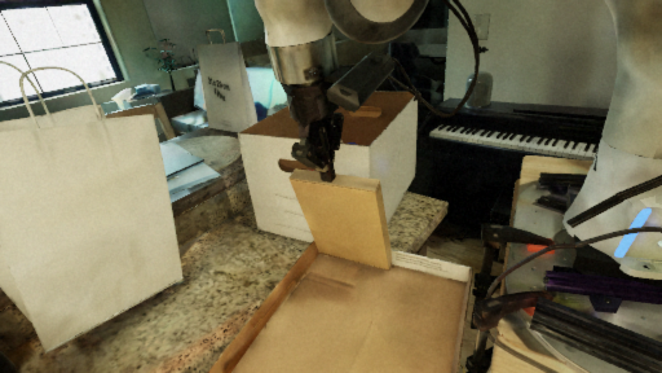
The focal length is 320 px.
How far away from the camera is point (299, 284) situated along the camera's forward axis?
65.6 centimetres

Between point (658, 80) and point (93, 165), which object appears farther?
point (93, 165)

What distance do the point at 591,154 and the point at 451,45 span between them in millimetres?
942

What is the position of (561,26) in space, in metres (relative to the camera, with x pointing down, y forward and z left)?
(-0.741, 1.507, -1.071)

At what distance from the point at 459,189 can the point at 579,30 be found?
3.233ft

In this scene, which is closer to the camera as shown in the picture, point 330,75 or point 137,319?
point 330,75

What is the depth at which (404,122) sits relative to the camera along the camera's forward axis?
782 millimetres

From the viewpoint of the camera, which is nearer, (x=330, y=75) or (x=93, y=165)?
(x=330, y=75)

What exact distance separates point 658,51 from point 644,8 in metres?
0.048

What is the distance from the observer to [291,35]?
1.228 ft

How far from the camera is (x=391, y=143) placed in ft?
2.304

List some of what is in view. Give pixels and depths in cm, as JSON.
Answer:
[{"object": "white paper bag", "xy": [83, 171], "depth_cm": 49.1}, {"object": "flat cardboard package", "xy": [348, 224], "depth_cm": 60.3}]

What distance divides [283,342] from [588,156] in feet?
4.398

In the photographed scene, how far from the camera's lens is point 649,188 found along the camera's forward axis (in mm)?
301

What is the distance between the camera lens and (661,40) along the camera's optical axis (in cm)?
35.2

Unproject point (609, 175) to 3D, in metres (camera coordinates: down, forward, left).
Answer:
(-0.014, 0.414, -0.355)

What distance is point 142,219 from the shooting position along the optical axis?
57.5cm

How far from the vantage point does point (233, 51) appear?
1.051 m
